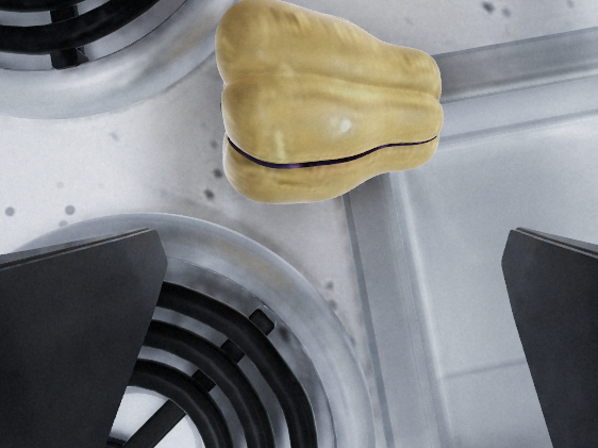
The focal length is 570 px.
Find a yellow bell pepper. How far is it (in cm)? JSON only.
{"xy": [276, 57], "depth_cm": 12.1}
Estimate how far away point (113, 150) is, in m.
0.171
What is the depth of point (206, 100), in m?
0.173
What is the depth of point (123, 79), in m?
0.162
